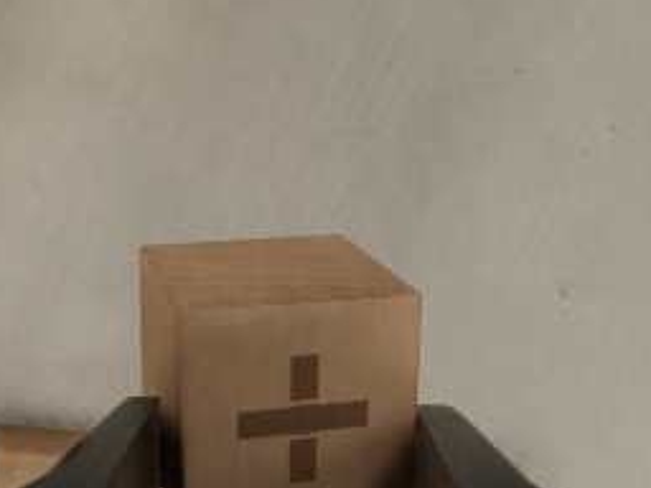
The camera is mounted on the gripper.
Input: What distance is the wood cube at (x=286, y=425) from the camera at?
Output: 13.5 cm
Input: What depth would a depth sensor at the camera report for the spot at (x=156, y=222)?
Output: 26.4 cm
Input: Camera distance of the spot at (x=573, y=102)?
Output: 28.8 cm
